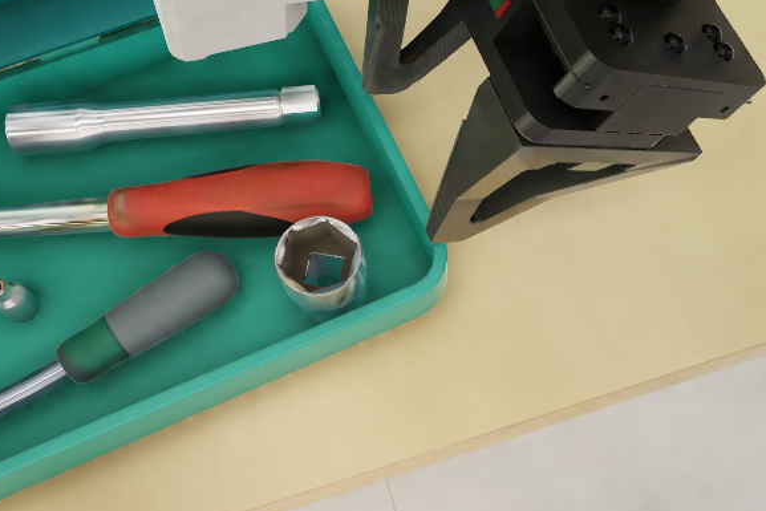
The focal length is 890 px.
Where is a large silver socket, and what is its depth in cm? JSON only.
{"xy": [320, 242], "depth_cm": 33.4}
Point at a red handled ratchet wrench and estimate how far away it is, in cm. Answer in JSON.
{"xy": [306, 189], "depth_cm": 34.6}
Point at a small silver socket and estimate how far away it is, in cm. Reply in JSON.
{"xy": [25, 308], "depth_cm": 33.5}
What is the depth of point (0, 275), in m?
0.35
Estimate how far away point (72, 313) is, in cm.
34.5
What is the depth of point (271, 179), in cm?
34.7
